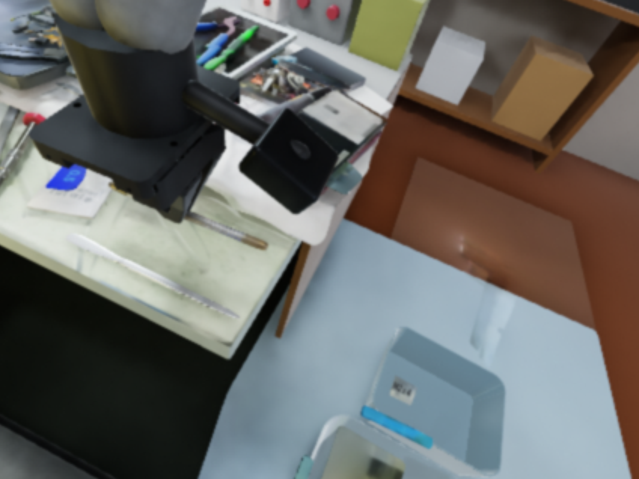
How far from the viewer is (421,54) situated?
1.346 m

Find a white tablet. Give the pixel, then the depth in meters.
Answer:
(237, 65), 0.438 meters

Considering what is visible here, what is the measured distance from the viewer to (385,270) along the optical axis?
744 mm

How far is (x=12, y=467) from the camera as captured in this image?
27.6cm

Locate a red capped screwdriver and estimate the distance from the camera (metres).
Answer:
[5, 173], 0.284 metres

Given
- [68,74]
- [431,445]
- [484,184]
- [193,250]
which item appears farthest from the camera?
[484,184]

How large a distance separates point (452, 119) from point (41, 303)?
1359 millimetres

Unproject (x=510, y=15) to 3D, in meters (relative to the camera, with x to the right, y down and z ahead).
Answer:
(0.649, -0.761, 1.174)

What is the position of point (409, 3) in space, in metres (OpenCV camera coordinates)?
(0.141, -0.370, 0.543)

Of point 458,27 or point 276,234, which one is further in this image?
point 458,27

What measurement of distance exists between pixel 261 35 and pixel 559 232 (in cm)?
96.0

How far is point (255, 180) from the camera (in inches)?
7.04

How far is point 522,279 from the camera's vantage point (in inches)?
32.59

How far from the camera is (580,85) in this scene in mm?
1027

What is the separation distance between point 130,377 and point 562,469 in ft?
2.259

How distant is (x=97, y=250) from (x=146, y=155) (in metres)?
0.133

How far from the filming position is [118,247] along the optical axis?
10.74 inches

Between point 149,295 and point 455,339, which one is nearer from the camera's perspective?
point 149,295

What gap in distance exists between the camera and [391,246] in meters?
0.796
